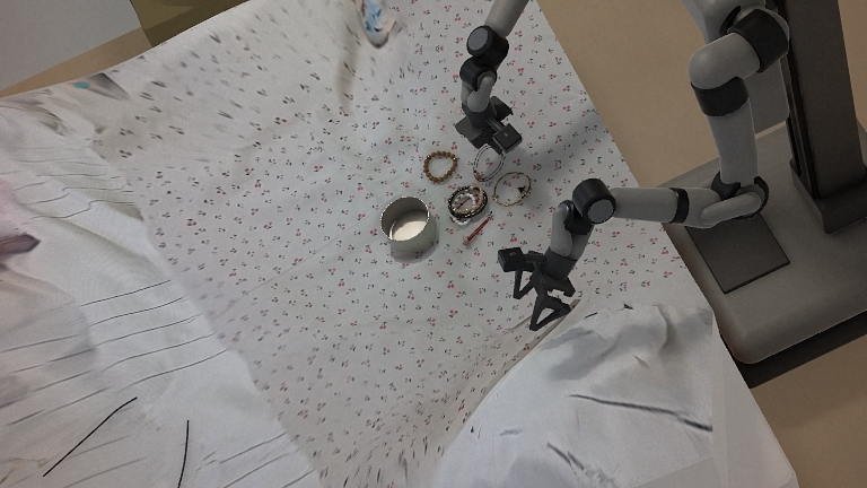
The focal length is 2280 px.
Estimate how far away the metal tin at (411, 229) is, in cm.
456.0
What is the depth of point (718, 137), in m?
3.983
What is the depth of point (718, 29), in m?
3.992
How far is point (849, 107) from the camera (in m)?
4.380
